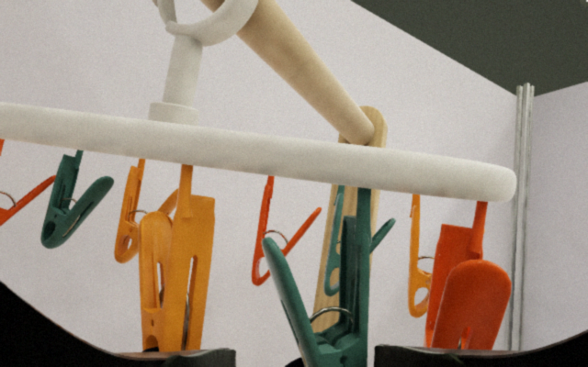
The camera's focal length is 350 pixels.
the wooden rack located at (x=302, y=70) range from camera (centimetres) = 23
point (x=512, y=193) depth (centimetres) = 12
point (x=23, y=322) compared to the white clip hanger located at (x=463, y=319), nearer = point (x=23, y=322)
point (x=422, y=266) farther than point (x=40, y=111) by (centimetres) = 60
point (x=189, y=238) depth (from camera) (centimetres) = 11
